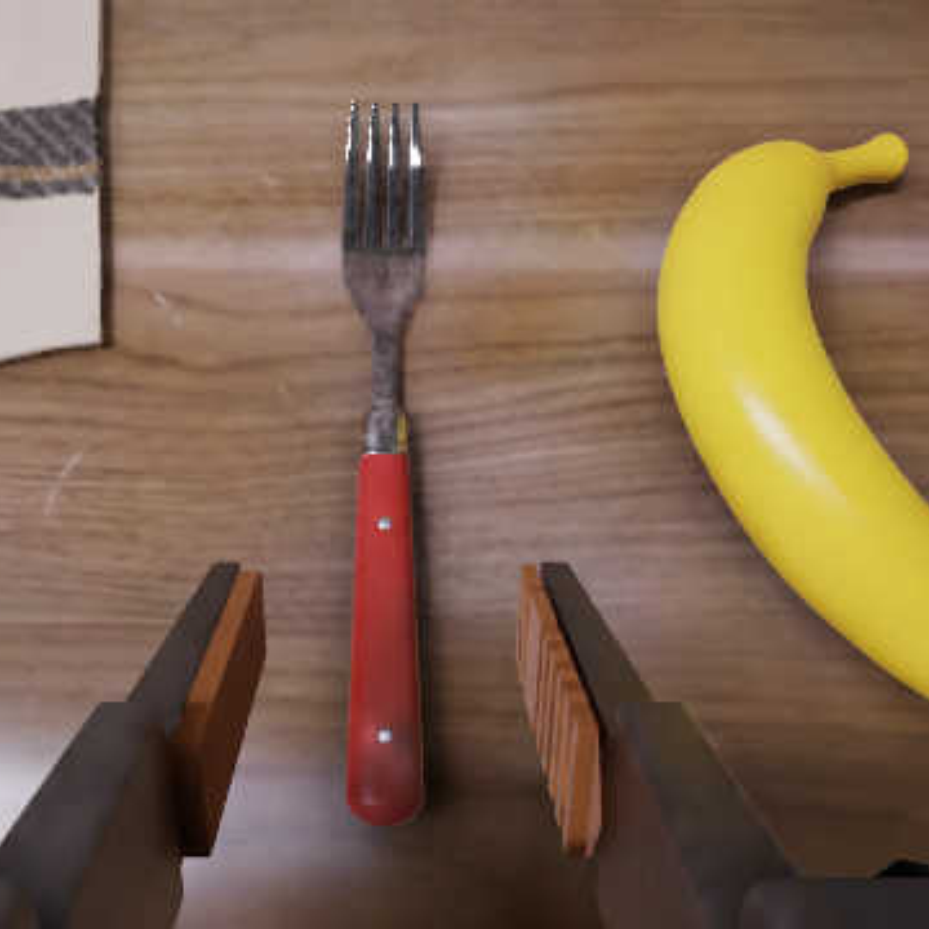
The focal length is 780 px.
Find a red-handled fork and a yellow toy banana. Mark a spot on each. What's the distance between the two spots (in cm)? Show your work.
Red-handled fork: pixel (380, 592), depth: about 18.5 cm
Yellow toy banana: pixel (863, 507), depth: about 17.3 cm
Difference across the image: about 10.9 cm
Depth difference = 18.5 - 17.3 = 1.2 cm
Total distance = sqrt(difference across the image^2 + depth difference^2) = sqrt(10.9^2 + 1.2^2) = 11.0 cm
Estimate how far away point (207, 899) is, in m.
0.176
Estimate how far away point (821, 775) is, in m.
0.186
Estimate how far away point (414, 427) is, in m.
0.216
